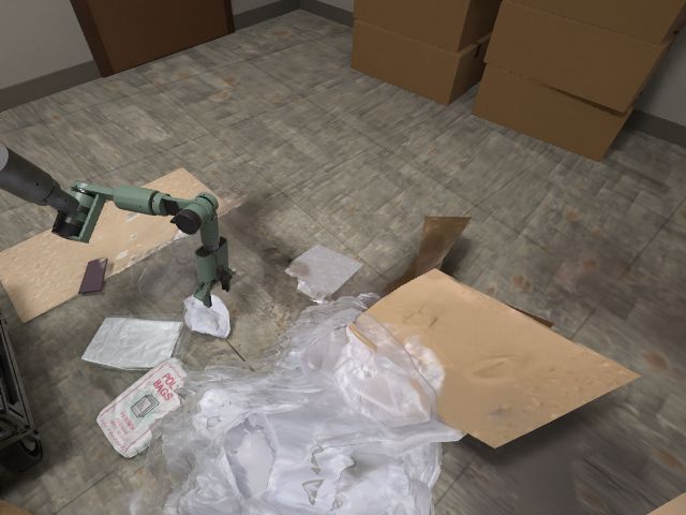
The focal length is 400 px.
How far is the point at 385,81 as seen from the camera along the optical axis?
2.48 meters

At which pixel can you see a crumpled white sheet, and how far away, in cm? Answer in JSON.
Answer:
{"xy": [219, 322], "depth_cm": 122.3}

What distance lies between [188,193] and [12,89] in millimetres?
1238

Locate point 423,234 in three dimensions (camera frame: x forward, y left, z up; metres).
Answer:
(1.614, -0.326, 0.093)

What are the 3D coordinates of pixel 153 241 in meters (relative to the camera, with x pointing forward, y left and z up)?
(1.520, 0.716, 0.059)

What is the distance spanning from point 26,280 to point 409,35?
2156 mm

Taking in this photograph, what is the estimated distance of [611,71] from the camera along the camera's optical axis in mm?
1747

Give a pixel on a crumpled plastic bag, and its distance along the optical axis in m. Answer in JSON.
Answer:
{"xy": [206, 489], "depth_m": 0.808}

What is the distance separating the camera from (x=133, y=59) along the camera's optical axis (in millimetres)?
2414

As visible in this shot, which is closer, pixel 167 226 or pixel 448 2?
pixel 167 226

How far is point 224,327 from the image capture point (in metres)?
1.26

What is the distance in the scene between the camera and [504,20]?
1.92 meters

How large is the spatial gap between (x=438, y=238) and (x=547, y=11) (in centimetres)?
122.8

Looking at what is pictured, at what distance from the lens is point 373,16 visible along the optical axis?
232.5cm

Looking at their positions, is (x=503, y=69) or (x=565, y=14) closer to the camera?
(x=565, y=14)

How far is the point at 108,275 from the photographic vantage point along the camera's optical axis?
4.620ft

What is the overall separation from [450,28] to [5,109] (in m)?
2.34

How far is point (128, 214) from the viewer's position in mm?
1610

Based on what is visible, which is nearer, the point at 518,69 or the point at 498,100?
the point at 518,69
